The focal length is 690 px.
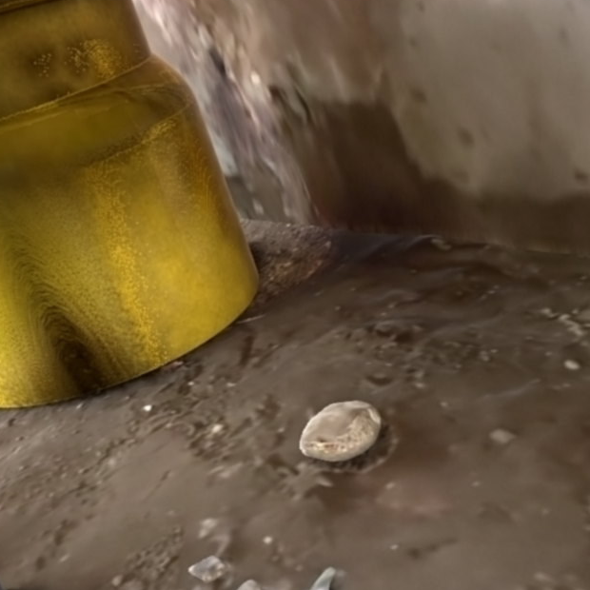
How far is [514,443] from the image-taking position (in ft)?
1.09

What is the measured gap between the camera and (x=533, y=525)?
0.29 metres

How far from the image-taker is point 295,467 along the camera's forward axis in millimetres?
363

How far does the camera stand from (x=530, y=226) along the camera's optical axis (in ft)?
1.67

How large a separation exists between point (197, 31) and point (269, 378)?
39.0 centimetres

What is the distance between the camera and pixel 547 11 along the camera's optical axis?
436mm

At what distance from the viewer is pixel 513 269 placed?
50.8 centimetres

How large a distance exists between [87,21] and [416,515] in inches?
14.66

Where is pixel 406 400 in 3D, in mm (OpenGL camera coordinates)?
(65, -61, -390)

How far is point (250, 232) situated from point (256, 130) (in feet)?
0.34

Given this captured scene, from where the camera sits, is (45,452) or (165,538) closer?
(165,538)

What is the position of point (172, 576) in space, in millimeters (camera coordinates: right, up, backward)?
(-56, -130, -314)

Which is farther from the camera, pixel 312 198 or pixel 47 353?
pixel 312 198

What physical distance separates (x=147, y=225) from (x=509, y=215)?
0.27 metres

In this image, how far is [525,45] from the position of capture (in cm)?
45.5

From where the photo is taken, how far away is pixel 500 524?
292 millimetres

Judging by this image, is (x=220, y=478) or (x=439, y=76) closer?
(x=220, y=478)
